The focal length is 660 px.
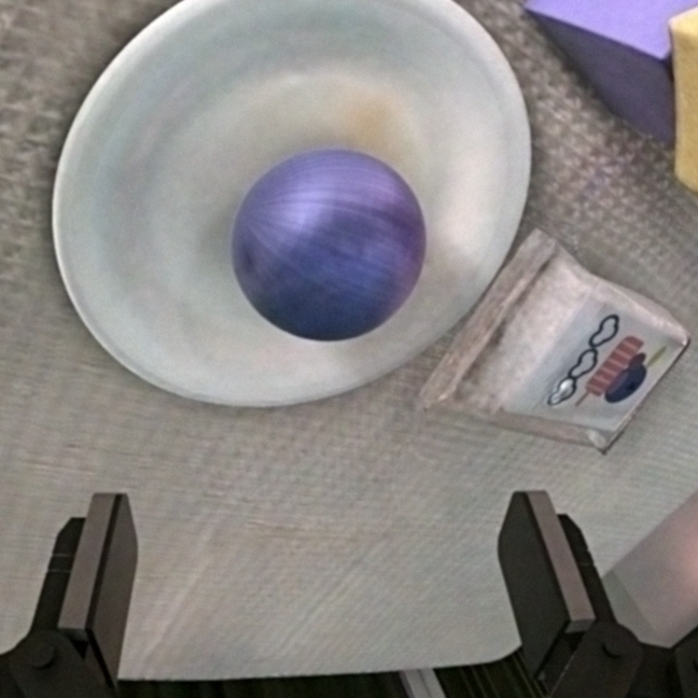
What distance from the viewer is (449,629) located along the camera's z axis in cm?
54.2

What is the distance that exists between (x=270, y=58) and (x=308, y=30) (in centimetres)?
1.5

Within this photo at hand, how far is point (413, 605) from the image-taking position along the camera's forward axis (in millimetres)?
485

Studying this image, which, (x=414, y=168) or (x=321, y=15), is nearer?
(x=321, y=15)

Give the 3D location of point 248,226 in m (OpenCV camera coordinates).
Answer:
(-0.029, -0.036, 0.189)

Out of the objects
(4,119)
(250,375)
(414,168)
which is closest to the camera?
(4,119)

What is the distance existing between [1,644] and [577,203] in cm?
39.8

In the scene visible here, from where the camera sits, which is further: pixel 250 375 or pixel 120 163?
pixel 250 375

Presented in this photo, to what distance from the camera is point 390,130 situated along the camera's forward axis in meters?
0.227

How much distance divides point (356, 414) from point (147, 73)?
19.0 cm

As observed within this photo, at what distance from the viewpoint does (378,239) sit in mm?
184

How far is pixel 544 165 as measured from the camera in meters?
0.263

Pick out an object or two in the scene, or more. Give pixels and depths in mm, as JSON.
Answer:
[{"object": "purple ball", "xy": [302, 233], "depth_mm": 181}, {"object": "white packet", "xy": [576, 354], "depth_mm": 302}]

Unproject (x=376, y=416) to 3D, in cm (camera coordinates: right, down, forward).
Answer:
(1.3, 3.3, 32.3)

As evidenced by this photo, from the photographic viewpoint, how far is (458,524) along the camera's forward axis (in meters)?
0.422

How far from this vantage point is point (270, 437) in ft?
1.004

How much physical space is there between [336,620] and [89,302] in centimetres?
33.4

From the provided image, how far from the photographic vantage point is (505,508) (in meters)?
0.434
